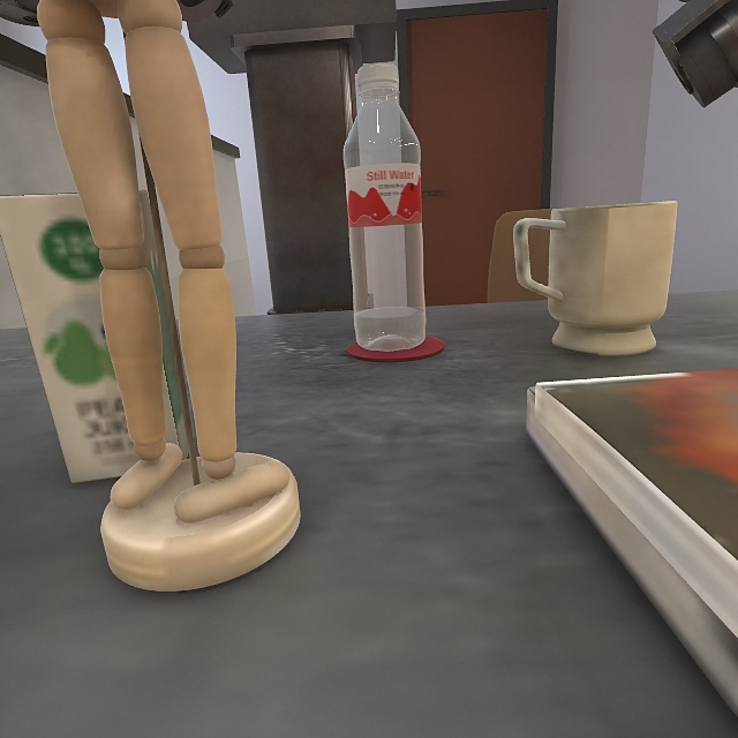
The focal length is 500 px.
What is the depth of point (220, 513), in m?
0.17
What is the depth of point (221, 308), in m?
0.16
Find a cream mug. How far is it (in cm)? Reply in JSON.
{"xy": [601, 265], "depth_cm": 36.4}
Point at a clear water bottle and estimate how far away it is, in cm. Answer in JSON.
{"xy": [381, 166], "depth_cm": 37.8}
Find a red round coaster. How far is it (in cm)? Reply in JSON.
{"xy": [435, 348], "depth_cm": 42.6}
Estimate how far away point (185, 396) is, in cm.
17.9
